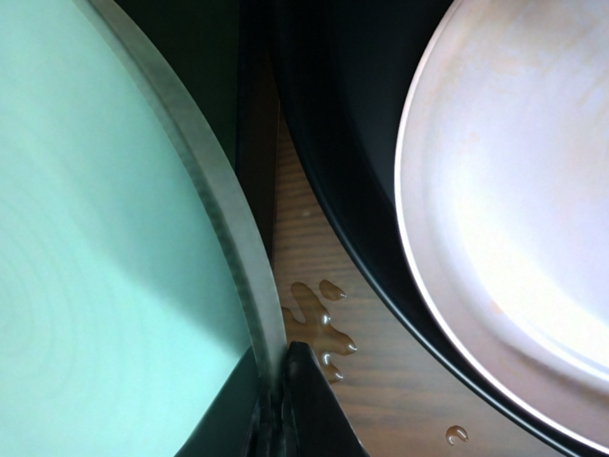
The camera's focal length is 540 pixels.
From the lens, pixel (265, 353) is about 75 mm away.
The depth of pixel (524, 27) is 180 mm.
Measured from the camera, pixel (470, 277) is 209 mm away.
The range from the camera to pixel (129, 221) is 104 mm.
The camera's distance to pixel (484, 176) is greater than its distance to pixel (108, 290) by 85 mm.
